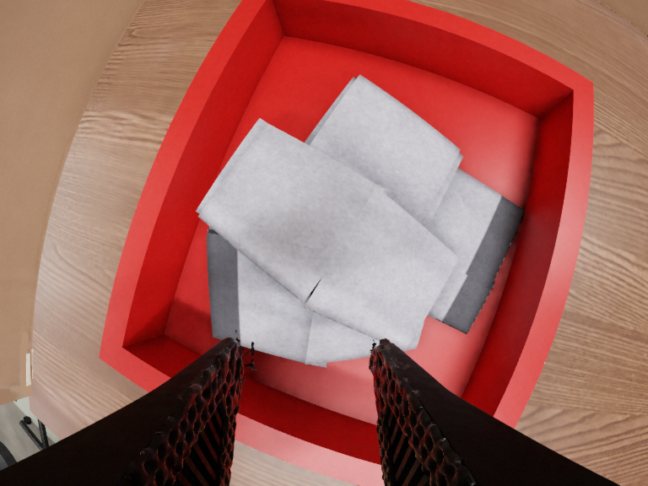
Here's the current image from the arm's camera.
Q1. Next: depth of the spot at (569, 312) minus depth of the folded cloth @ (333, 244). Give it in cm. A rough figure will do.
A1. 5 cm

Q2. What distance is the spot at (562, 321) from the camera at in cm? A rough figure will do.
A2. 22 cm

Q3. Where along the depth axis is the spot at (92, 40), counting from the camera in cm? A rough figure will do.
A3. 25 cm

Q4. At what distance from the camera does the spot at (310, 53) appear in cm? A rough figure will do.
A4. 26 cm

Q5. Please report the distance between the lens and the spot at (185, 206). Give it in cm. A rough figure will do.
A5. 23 cm

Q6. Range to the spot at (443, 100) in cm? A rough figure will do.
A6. 24 cm

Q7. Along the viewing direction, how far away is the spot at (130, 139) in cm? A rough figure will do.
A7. 28 cm

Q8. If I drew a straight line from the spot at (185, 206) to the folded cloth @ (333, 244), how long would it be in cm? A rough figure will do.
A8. 13 cm

